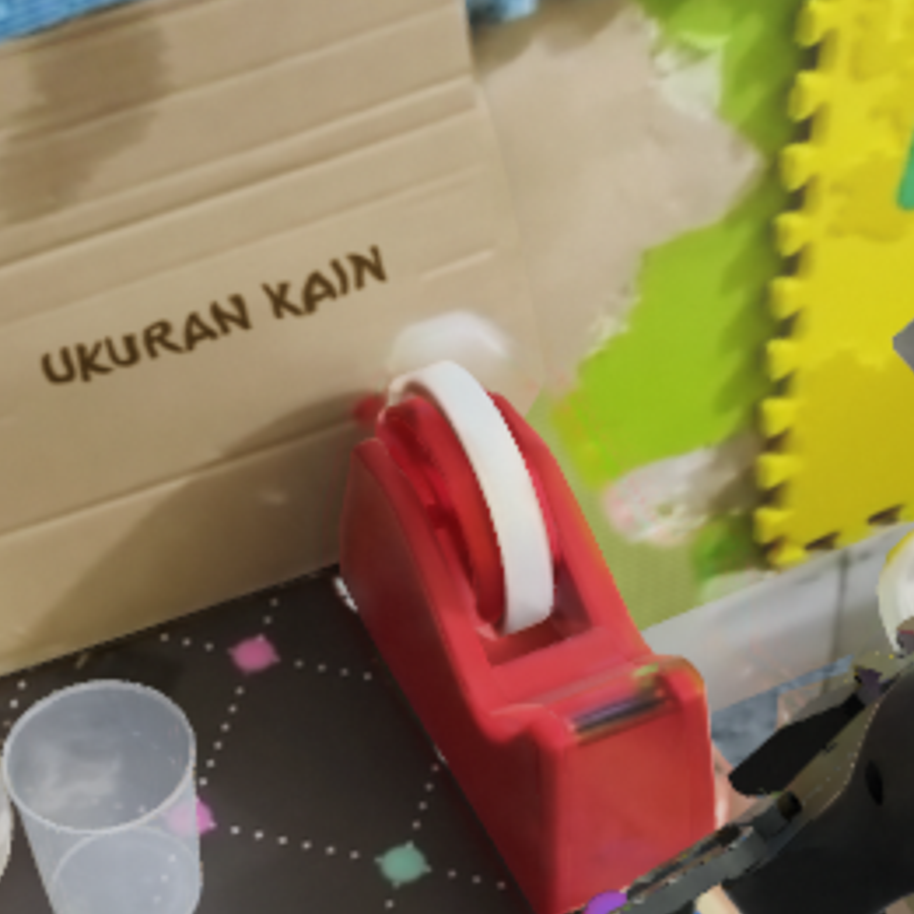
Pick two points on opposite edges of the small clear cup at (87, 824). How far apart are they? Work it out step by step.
True size ~ 5.2 cm
Edges: (31, 847), (192, 784)
Size in pixels = sqrt((192 - 31)**2 + (847 - 784)**2) = 173 px
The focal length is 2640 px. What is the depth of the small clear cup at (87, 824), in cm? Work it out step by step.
Distance = focal length * true size / size in pixels = 2640 * 5.2 / 173 = 79.4 cm
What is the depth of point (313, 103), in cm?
80.0
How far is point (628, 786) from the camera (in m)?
0.78
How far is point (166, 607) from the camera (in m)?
0.89
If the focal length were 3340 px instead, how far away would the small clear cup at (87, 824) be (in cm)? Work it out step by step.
Distance = focal length * true size / size in pixels = 3340 * 5.2 / 173 = 100.4 cm
